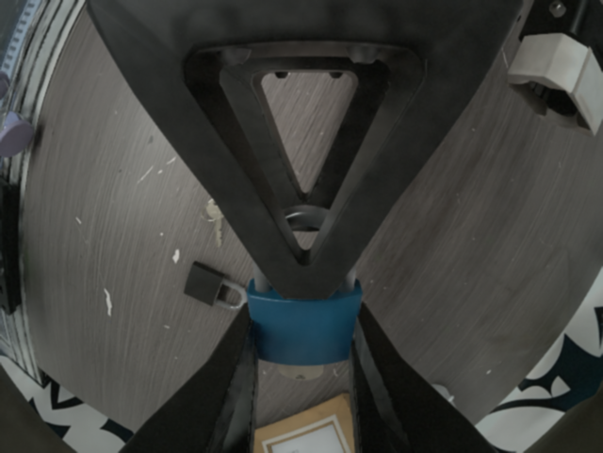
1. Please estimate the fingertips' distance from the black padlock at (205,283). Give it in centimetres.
13.5 cm.
